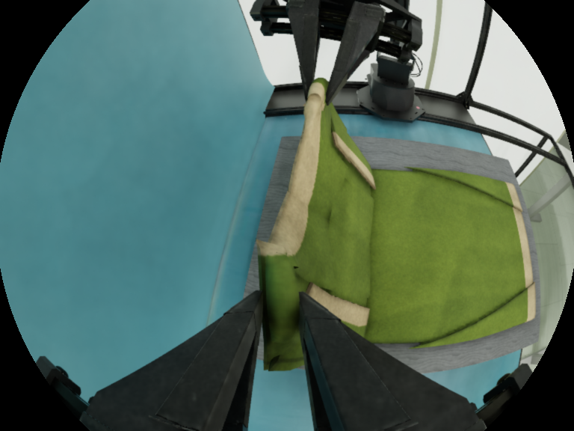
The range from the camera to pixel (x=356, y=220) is 21.7 centimetres.
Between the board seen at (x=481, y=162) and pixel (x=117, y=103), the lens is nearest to pixel (x=117, y=103).
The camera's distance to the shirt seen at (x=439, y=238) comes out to 21.2 centimetres.
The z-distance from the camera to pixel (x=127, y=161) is 19.9 centimetres.
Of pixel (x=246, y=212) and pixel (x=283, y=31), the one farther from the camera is pixel (x=246, y=212).
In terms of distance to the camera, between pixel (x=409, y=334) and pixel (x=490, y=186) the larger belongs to pixel (x=490, y=186).
